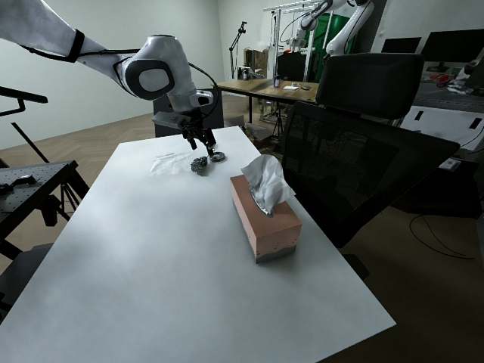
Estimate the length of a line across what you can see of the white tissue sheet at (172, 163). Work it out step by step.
True size ≈ 18.7 cm
Edges: (152, 167), (190, 160)
Size in pixels = √((190 − 152)² + (167 − 160)²) = 39 px
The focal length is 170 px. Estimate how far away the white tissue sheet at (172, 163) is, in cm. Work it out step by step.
Distance = focal length × true size / size in pixels = 170 × 18.7 / 39 = 81.5 cm
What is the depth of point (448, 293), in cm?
96.9
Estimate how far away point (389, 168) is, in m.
0.475
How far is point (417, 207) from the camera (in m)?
1.388
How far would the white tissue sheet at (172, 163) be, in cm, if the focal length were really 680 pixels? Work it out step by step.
Distance = focal length × true size / size in pixels = 680 × 18.7 / 39 = 326.1 cm
